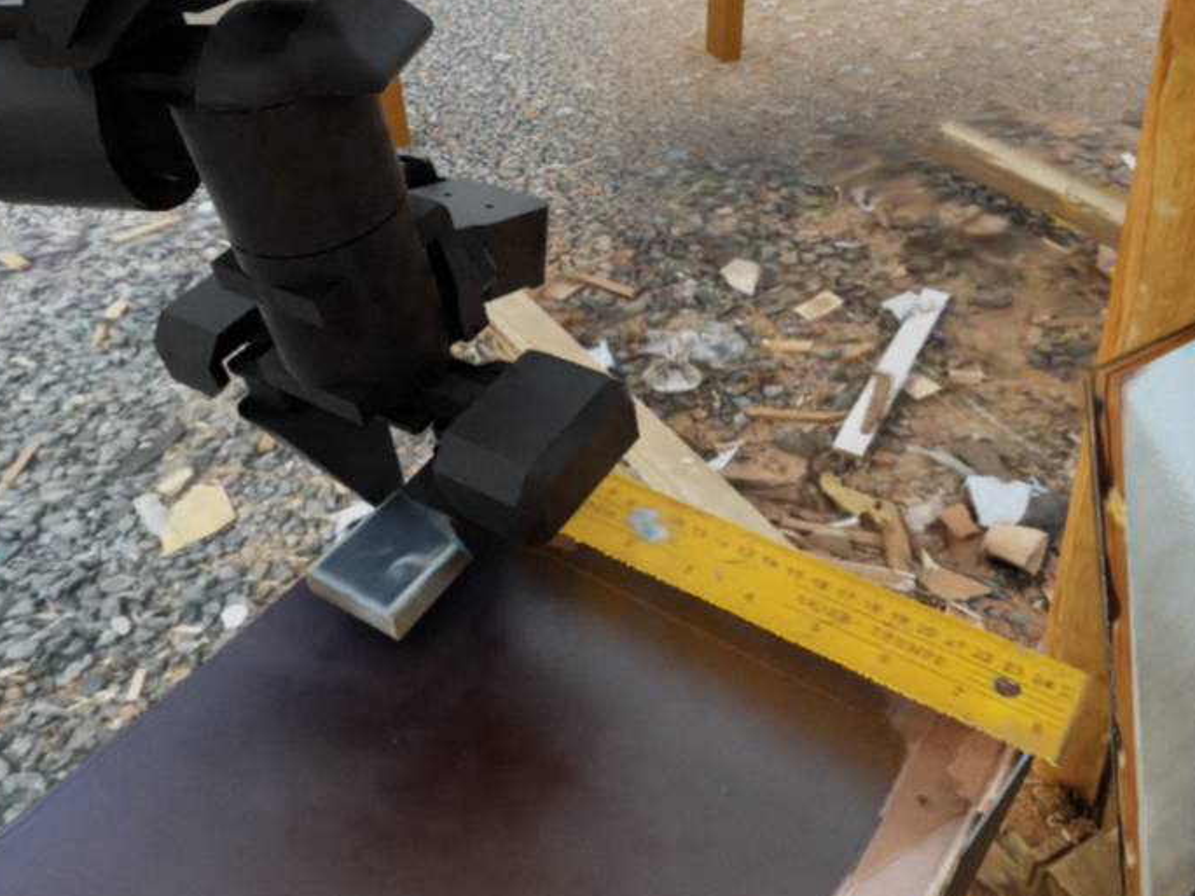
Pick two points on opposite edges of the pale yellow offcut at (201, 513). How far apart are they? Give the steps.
Actual span ≈ 6.3 cm
Opposite edges: (174, 532), (219, 503)
Span in pixels = √((219 − 174)² + (532 − 503)²) = 54 px
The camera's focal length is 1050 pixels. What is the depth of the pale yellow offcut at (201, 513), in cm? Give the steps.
Distance from the camera = focal length × actual span / span in pixels = 1050 × 6.3 / 54 = 122.5 cm
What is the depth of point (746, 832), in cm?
34.6
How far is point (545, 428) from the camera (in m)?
0.32
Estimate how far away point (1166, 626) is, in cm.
62.6
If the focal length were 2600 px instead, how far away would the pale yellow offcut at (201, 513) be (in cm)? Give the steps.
Distance from the camera = focal length × actual span / span in pixels = 2600 × 6.3 / 54 = 303.3 cm
